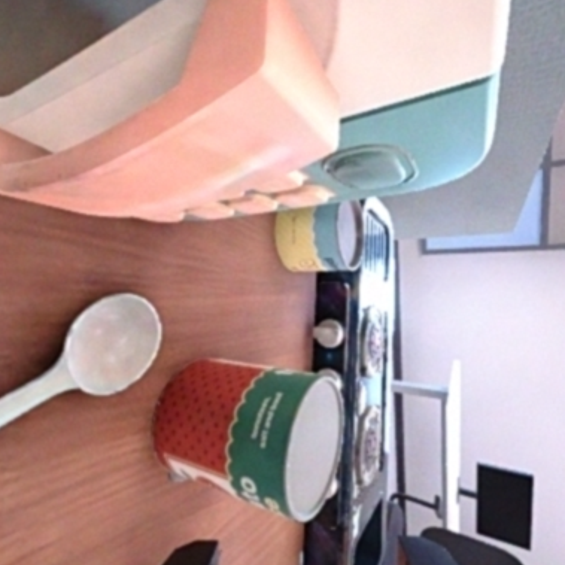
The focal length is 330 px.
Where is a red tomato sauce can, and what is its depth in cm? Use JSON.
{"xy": [288, 436], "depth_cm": 13.4}
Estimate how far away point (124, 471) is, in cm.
15.8
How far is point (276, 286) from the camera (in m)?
0.28
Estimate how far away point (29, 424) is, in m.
0.12
